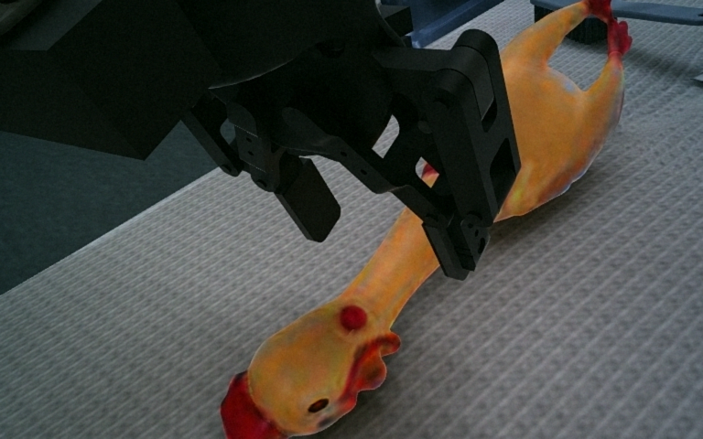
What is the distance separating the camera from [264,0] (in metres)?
0.15

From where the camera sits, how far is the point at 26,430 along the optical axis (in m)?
0.28

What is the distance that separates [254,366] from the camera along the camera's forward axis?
0.23 meters

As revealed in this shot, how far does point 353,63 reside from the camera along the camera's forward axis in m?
0.17

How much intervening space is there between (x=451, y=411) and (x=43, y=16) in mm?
198

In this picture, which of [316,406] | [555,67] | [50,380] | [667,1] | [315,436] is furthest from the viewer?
[667,1]

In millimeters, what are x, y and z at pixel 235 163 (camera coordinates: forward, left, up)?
(259, 50, 24)

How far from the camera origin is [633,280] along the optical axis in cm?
27.9

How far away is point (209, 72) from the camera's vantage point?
0.390 ft

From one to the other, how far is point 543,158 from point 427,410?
140mm

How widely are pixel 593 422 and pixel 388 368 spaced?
0.09 metres

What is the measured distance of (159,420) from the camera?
26.6 centimetres

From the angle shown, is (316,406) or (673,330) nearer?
(316,406)

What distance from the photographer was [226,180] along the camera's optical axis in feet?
1.49

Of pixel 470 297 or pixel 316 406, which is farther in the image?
pixel 470 297

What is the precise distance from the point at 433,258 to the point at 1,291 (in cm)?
190.1

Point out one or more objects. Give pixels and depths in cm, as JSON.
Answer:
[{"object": "rubber chicken", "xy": [303, 367], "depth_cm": 21.9}]

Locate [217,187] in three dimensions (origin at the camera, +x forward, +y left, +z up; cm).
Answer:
(44.9, 10.1, 2.4)
